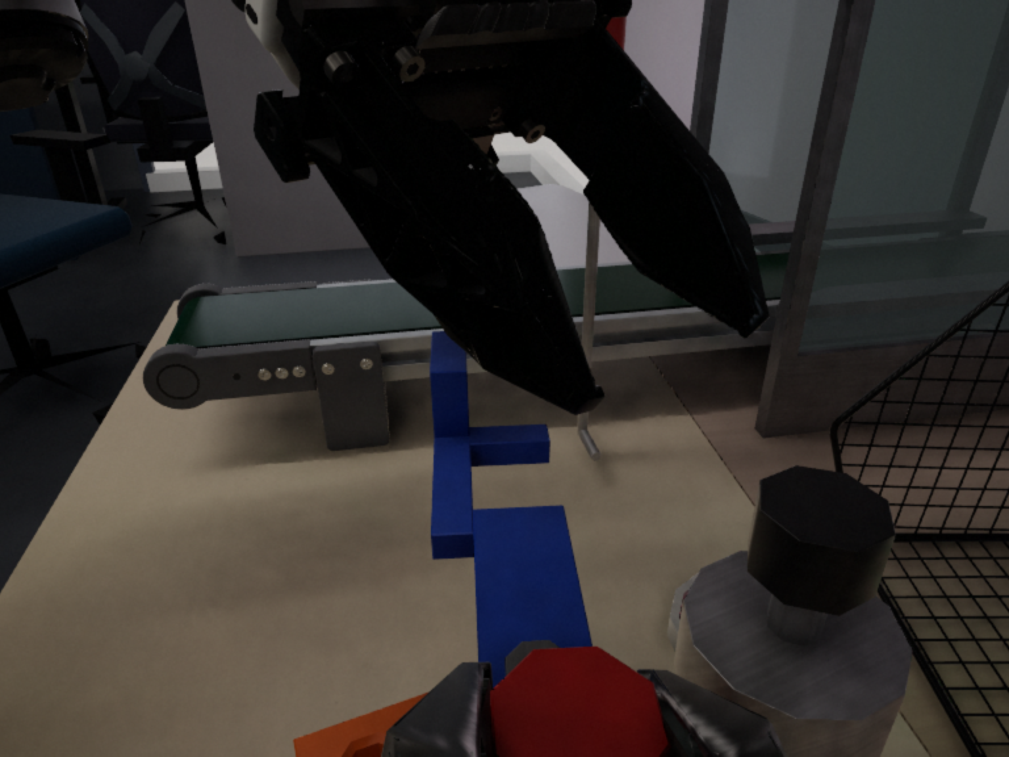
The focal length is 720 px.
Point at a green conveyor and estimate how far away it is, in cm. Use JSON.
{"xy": [225, 350], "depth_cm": 42.4}
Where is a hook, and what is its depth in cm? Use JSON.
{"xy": [589, 335], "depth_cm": 41.3}
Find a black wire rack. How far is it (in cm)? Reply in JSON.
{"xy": [1004, 536], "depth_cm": 38.4}
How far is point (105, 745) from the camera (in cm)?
29.0
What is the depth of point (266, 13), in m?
0.148
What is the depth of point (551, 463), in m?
0.451
